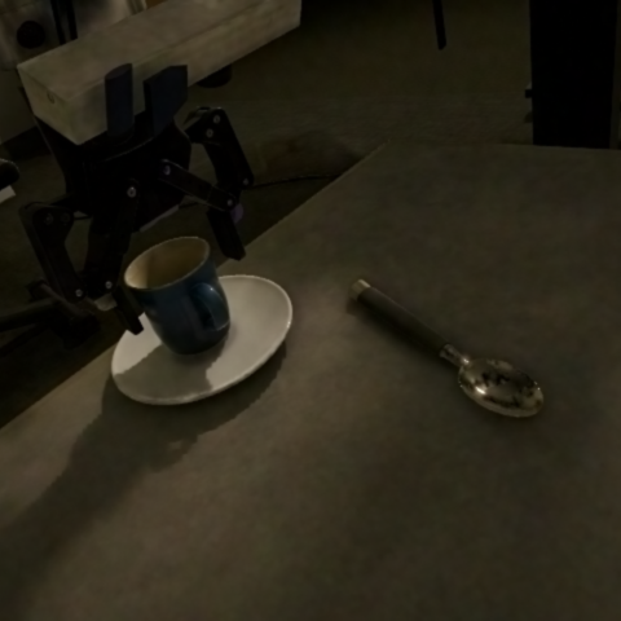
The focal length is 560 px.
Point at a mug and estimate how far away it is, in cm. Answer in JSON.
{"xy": [174, 308], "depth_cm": 37.2}
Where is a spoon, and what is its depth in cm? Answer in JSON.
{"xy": [480, 381], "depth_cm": 31.1}
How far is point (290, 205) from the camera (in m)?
1.59
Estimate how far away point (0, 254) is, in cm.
202.0
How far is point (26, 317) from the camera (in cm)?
142.1
